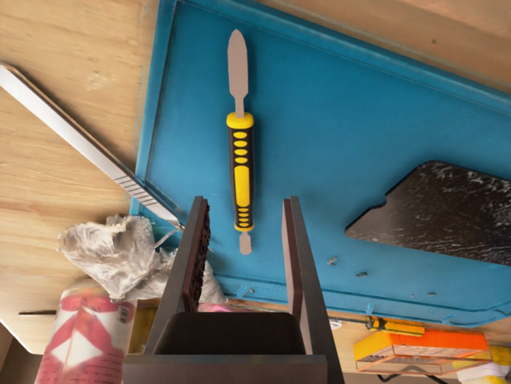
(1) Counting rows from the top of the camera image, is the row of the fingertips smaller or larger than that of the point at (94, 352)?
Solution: The row number is smaller for the fingertips.
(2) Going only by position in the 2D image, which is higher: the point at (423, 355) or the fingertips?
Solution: In the 2D image, the fingertips appear higher than the point at (423, 355).
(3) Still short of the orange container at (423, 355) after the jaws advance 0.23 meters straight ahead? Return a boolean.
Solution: False
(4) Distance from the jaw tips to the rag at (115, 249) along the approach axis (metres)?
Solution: 0.018 meters from the fingertips.
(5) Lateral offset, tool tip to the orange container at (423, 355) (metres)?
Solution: 0.180 meters right, roughly.
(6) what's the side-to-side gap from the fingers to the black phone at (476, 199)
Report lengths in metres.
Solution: Roughly 0.114 meters right for the black phone at (476, 199).
